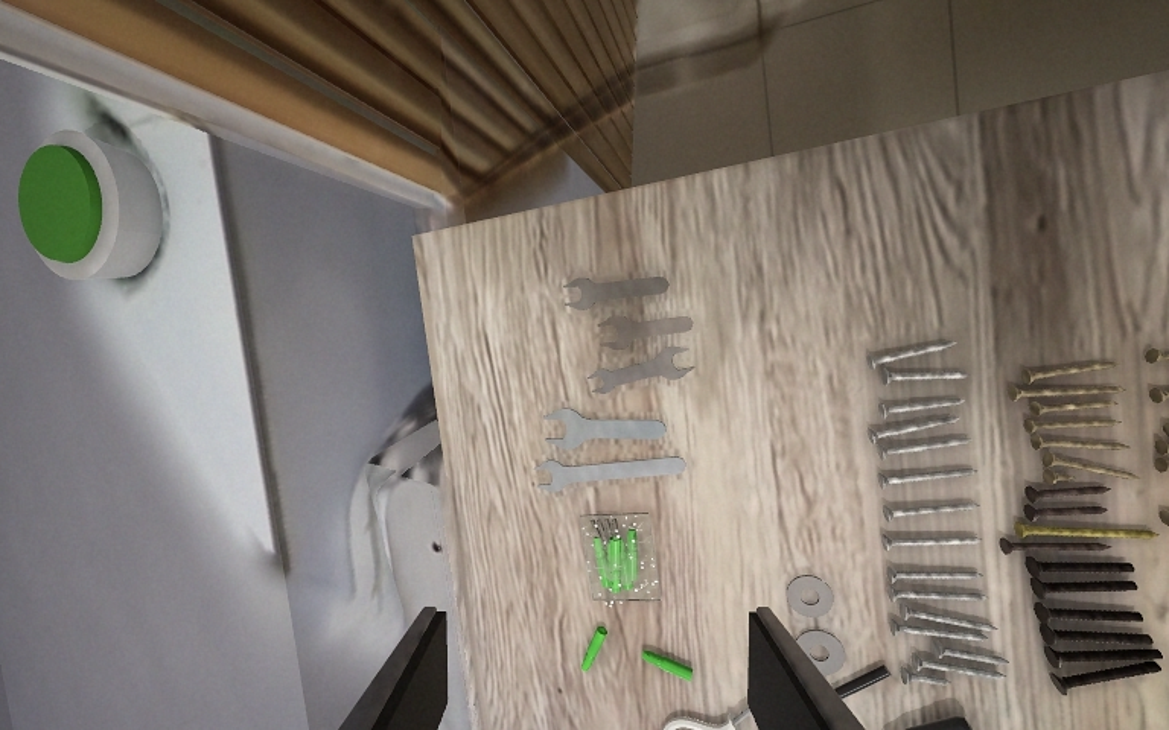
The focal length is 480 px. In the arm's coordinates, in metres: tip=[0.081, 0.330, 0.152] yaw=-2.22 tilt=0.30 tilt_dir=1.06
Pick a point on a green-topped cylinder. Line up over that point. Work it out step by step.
Green-topped cylinder: at (79, 231)
Where the gripper would land: (659, 500)
Offset right in the picture ~ -0.260 m
Offset up in the picture ~ 0.141 m
Picture right, in the arm's axes = (cos(yaw), sin(yaw)) = (cos(-2.22), sin(-2.22)) = (-0.605, -0.797)
Picture up, in the arm's axes = (-sin(yaw), cos(yaw)) = (0.797, -0.605)
Move = offset right * picture right + offset up * picture up = -0.260 * (-0.605, -0.797) + 0.141 * (0.797, -0.605) = (0.270, 0.122) m
Target = tip + move = (0.081, 0.330) + (0.270, 0.122) = (0.351, 0.452) m
Length of the move = sqrt(0.270**2 + 0.122**2) = 0.296 m
Lined up already (within 0.02 m)? 0.296 >= 0.02, so no
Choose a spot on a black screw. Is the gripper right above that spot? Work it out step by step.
Black screw: at (1099, 656)
Where the gripper would land: (659, 500)
Offset right in the picture ~ 0.191 m
Offset up in the picture ~ -0.047 m
Picture right, in the arm's axes = (cos(yaw), sin(yaw)) = (cos(-2.22), sin(-2.22)) = (-0.605, -0.797)
Picture up, in the arm's axes = (-sin(yaw), cos(yaw)) = (0.797, -0.605)
Move = offset right * picture right + offset up * picture up = 0.191 * (-0.605, -0.797) + (-0.047) * (0.797, -0.605) = (-0.153, -0.124) m
Target = tip + move = (0.081, 0.330) + (-0.153, -0.124) = (-0.072, 0.206) m
Length of the move = sqrt((-0.153)**2 + (-0.124)**2) = 0.197 m
Lined up (within 0.02 m)? 0.197 >= 0.02, so no
